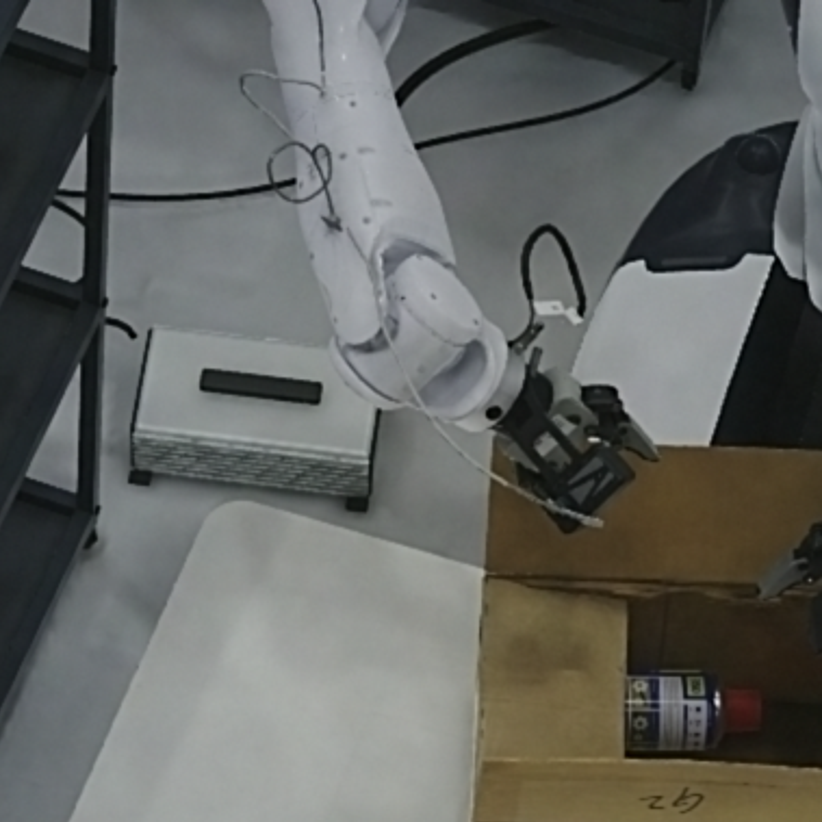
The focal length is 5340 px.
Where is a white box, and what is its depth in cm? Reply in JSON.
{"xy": [204, 397], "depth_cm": 520.5}
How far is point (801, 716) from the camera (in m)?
4.419
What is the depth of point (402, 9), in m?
4.127
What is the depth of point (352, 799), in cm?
435.7
